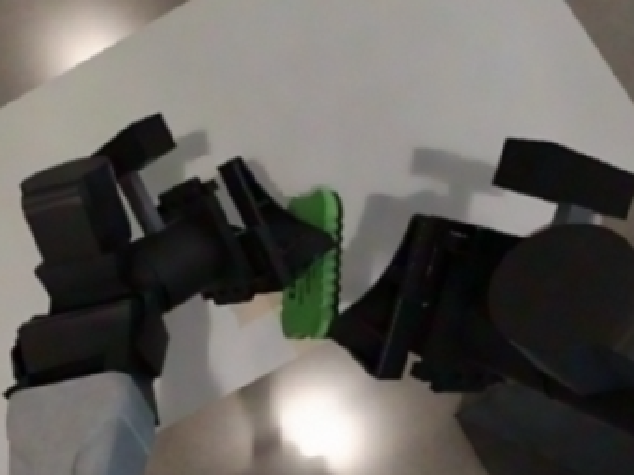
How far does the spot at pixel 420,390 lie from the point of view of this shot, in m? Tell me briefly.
Looks like 1.311 m.
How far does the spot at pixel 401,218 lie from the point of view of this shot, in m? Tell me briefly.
Looks like 0.621 m.
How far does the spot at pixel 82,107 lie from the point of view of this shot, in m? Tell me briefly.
Looks like 0.639 m.
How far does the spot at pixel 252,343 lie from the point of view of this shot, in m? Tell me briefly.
Looks like 0.596 m.
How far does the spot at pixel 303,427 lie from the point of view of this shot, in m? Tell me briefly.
Looks like 1.291 m.
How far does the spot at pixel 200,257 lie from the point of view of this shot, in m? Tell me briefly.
Looks like 0.417 m.
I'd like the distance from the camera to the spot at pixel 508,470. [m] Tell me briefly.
1.068 m, roughly.
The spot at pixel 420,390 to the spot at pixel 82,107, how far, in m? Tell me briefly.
Estimated: 0.950 m.
